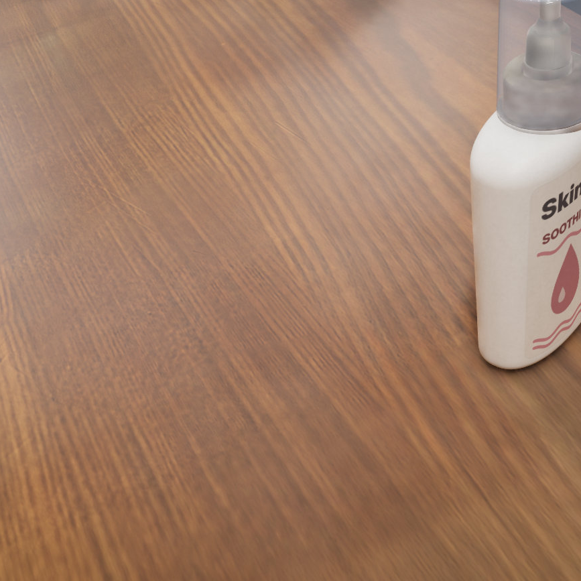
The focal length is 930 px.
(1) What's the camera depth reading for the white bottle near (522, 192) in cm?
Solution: 28.7
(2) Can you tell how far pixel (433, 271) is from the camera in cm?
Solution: 39.5
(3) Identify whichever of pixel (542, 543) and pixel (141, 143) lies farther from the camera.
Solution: pixel (141, 143)
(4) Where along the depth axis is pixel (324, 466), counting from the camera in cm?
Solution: 32.7
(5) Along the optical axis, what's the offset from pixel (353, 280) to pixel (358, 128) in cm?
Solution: 9.0
